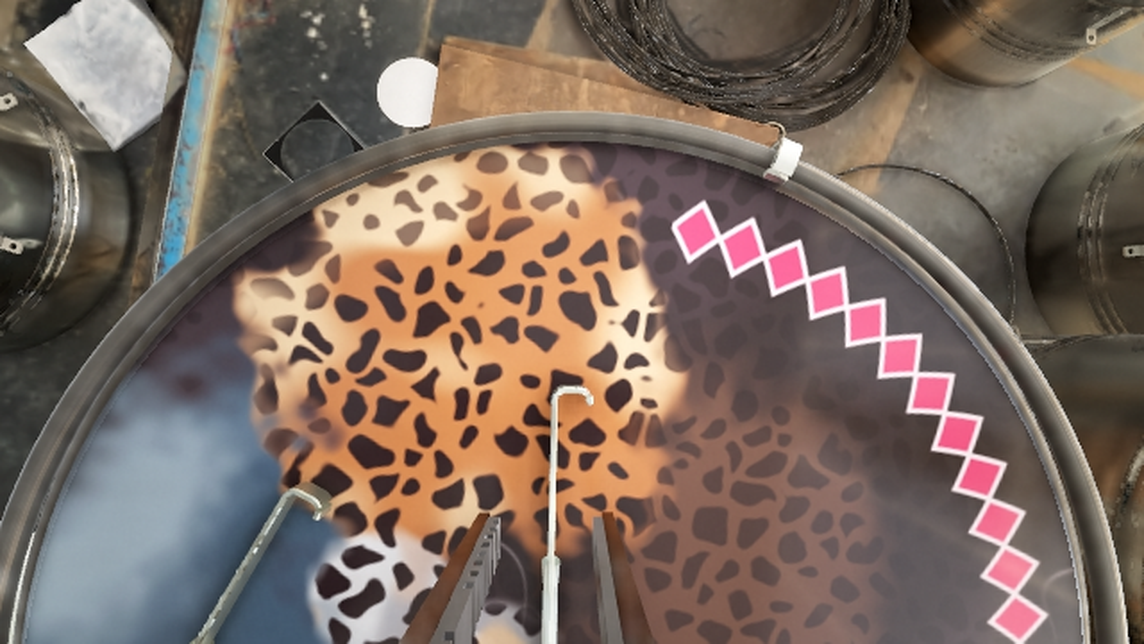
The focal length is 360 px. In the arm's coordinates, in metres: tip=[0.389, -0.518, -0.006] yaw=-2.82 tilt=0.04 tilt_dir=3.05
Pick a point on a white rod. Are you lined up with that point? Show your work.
White rod: at (549, 601)
Going straight down, the gripper lands at: (547, 504)
Offset right in the image: about 0.001 m
Offset up in the image: about -0.031 m
Image right, in the arm's axes = (cos(yaw), sin(yaw)) = (cos(-2.82), sin(-2.82)) = (-0.949, -0.316)
Image up, in the arm's axes = (-sin(yaw), cos(yaw)) = (0.316, -0.949)
Move = offset right * image right + offset up * image up = 0.001 * (-0.949, -0.316) + (-0.031) * (0.316, -0.949) = (-0.011, 0.029) m
New position = tip + move = (0.389, -0.518) + (-0.011, 0.029) = (0.378, -0.489) m
Distance to move = sqrt((-0.011)^2 + 0.029^2) = 0.031 m
Lined up (within 0.02 m)? 0.031 >= 0.02, so no
